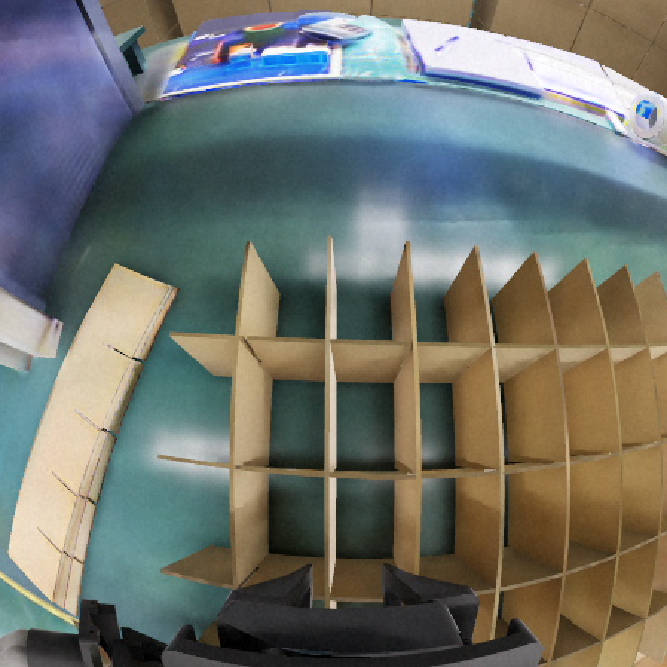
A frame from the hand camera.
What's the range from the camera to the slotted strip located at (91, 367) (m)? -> 0.315 m
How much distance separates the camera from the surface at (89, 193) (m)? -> 0.419 m
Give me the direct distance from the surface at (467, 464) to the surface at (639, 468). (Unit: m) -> 0.175 m
